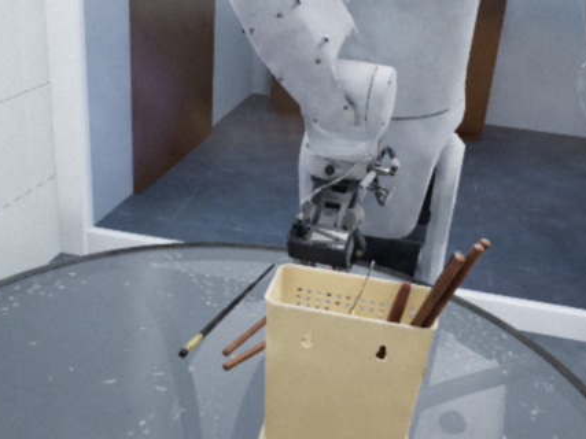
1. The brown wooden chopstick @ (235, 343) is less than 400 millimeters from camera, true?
No
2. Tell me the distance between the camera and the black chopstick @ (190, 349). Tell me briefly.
About 795 millimeters.
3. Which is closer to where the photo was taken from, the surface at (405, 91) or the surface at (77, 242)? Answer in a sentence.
The surface at (405, 91) is nearer.
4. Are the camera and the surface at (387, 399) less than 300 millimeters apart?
No
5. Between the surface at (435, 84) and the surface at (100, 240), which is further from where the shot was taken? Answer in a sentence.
The surface at (100, 240) is farther.
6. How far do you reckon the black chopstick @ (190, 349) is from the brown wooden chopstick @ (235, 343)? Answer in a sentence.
They're about 50 millimeters apart.
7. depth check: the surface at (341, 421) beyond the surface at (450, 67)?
No
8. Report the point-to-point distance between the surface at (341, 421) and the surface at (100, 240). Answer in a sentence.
My estimate is 1956 millimeters.
